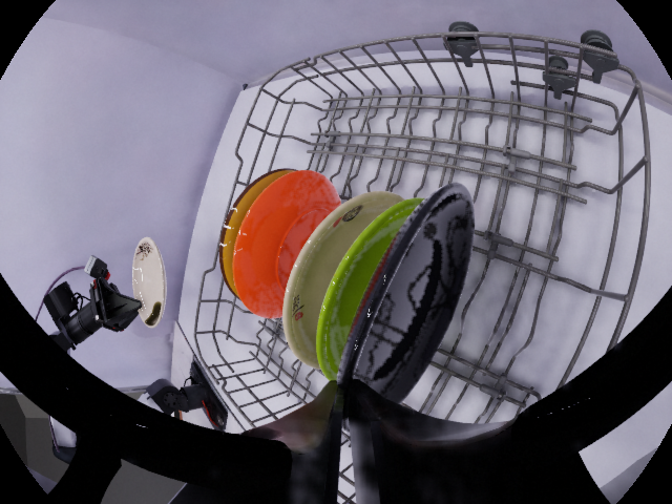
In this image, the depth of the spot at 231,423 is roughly 46.4 cm.
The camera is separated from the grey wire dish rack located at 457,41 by 15.3 cm.
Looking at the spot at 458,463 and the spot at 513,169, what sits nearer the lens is the spot at 458,463.
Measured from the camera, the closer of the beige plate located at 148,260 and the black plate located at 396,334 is the black plate.
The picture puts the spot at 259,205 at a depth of 19.1 cm.
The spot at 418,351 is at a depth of 18.5 cm.
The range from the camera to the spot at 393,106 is 27.5 cm.
